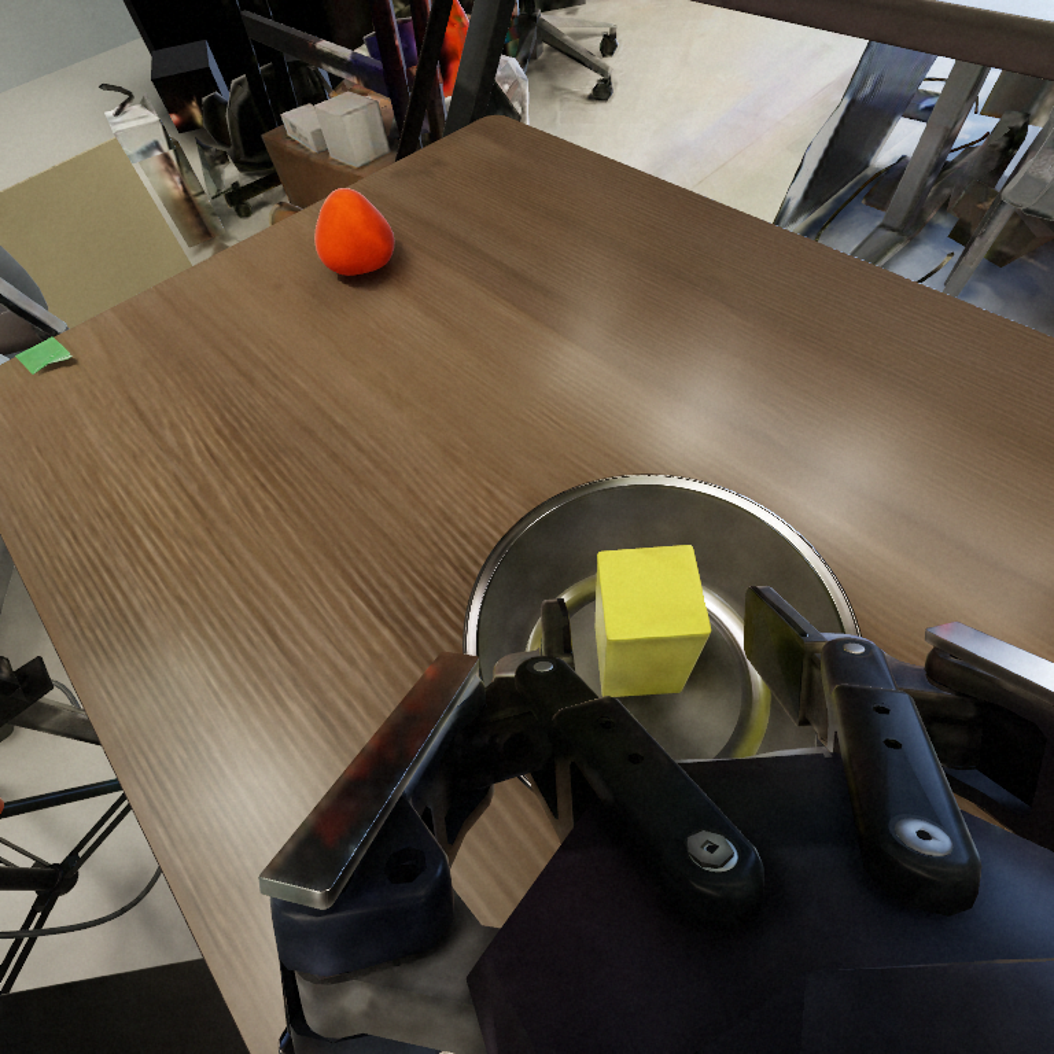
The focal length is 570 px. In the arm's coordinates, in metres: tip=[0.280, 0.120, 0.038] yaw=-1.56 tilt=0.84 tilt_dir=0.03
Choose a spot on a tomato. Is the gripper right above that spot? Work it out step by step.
Tomato: at (349, 214)
Spot straight below the gripper: (638, 674)
Error right in the image ≈ -0.133 m
Error up in the image ≈ 0.268 m
Image right, in the arm's axes = (cos(yaw), sin(yaw)) = (cos(-1.56), sin(-1.56)) = (0.011, -1.000)
Image up, in the arm's axes = (-sin(yaw), cos(yaw)) = (1.000, 0.011)
Move = error right × image right + error up × image up = -0.133 × (0.011, -1.000) + 0.268 × (1.000, 0.011) = (0.267, 0.136) m
Goal = tip + move = (0.280, 0.120) + (0.267, 0.136) = (0.547, 0.256) m
Distance to move = √(0.267² + 0.136²) = 0.300 m
Lined up (within 0.02 m)? 0.300 ≥ 0.02, so no
